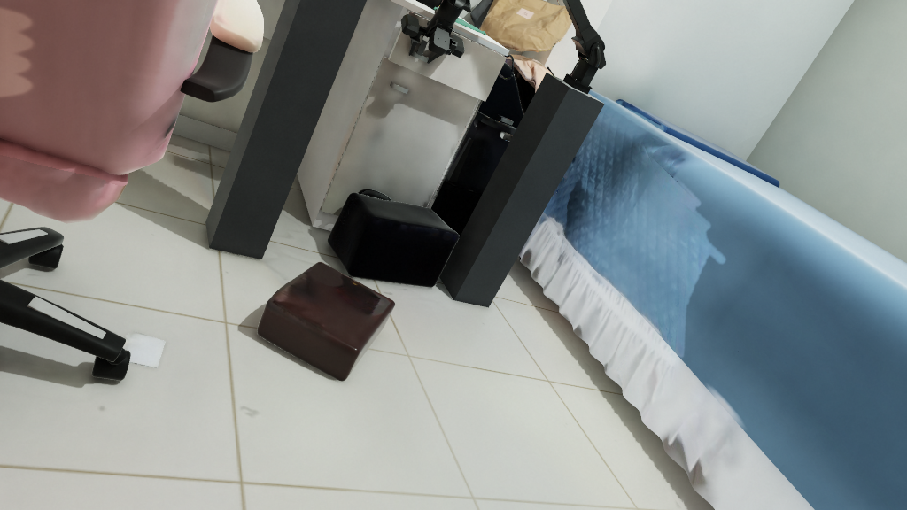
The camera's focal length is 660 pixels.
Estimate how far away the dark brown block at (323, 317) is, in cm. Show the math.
Real size: about 24.6 cm
Endpoints: (276, 292), (371, 343)
Size in the image = sqrt((371 - 276)^2 + (343 - 292)^2) = 108 px
Distance = focal length * real size / size in the image = 660 * 24.6 / 108 = 150.3 cm
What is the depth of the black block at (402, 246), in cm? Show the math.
Real size: about 36.8 cm
Endpoints: (334, 224), (447, 261)
Size in the image = sqrt((447 - 334)^2 + (261 - 224)^2) = 119 px
Distance = focal length * real size / size in the image = 660 * 36.8 / 119 = 204.1 cm
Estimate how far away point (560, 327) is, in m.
2.32
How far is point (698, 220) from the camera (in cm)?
184.8
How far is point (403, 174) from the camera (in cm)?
211.4
